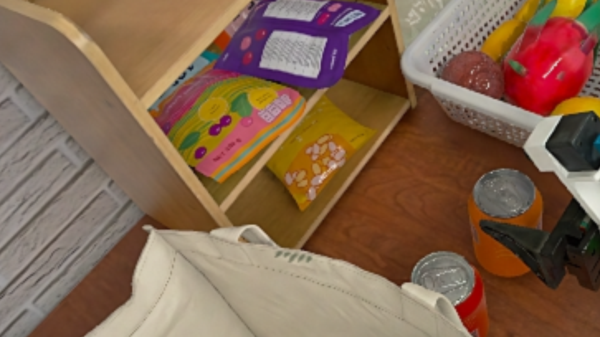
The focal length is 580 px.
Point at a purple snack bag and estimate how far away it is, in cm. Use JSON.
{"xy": [278, 27], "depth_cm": 63.1}
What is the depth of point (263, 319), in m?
0.582
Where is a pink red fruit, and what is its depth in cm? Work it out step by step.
Position in the image: (556, 63)
Edges: (527, 24), (593, 67)
Size in pixels = √((593 − 527)² + (67 − 24)²) = 79 px
Real size ≈ 8.8 cm
Distance = focal length × real size / size in pixels = 580 × 8.8 / 79 = 64.6 cm
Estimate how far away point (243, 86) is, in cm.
60.2
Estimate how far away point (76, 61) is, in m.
0.423
